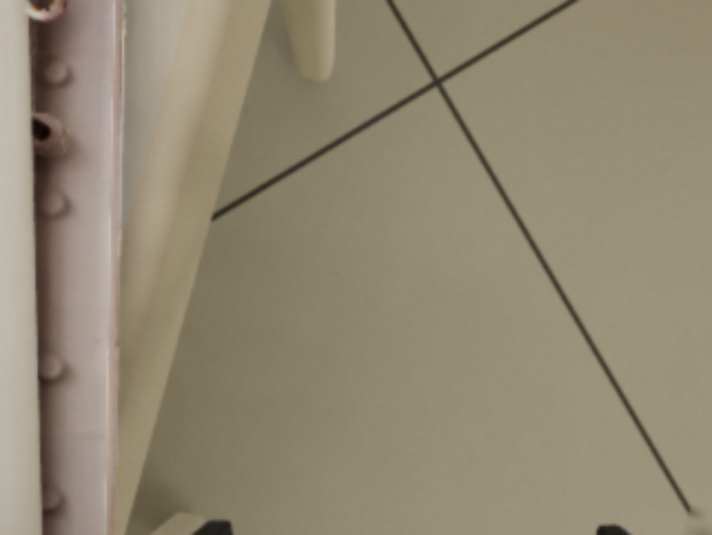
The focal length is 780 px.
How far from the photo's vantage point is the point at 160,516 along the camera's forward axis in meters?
0.818

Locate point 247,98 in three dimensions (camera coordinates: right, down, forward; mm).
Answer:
(-112, -175, 865)

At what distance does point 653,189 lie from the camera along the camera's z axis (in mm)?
884

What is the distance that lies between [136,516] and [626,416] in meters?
0.547

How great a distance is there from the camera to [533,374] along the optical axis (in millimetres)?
856

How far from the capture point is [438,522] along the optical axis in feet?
2.735

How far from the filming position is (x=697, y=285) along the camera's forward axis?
877 millimetres

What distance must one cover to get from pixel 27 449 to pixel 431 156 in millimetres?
781

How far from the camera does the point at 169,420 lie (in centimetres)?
82.8

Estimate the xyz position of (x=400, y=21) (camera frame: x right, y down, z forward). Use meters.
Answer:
(0.051, -0.264, 0.884)

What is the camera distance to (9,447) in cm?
11.5

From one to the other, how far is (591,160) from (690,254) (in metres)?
0.158

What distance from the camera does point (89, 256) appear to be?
0.127 m

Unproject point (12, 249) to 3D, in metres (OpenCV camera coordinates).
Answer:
(-0.049, -0.002, 0.119)

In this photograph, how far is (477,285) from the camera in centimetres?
86.1
